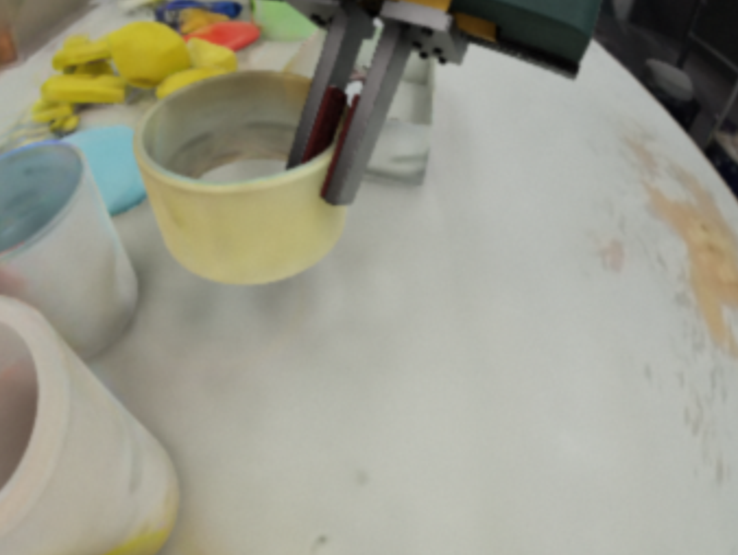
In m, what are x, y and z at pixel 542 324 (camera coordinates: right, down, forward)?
(0.115, 0.031, 0.269)

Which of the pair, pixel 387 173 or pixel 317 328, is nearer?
pixel 317 328

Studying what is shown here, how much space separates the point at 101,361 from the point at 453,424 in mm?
203

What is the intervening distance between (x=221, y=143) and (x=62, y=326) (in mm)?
133

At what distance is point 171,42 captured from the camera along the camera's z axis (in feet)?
1.196

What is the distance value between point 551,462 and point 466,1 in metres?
0.222

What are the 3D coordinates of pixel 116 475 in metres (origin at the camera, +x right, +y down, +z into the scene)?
(-0.080, 0.066, 0.114)

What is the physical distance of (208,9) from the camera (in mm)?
528

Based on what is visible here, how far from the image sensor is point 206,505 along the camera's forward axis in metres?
0.179

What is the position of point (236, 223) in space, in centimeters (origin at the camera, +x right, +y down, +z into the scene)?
(-4.7, -1.9, 14.9)

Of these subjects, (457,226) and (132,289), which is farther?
(457,226)

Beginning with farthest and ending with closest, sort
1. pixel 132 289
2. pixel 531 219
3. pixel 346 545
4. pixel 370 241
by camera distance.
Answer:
pixel 531 219
pixel 370 241
pixel 132 289
pixel 346 545

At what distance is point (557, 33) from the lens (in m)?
0.115

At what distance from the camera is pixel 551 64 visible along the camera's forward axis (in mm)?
134

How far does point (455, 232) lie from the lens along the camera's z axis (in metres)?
0.311

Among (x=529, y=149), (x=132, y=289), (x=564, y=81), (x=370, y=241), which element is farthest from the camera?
(x=564, y=81)

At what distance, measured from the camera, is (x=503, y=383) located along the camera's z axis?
240 mm

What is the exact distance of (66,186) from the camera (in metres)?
0.215

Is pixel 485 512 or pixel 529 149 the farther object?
pixel 529 149

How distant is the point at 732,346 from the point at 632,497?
18.1 cm

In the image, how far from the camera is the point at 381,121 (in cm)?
15.5

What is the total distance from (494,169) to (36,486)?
0.379 meters

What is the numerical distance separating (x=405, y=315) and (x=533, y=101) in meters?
0.357
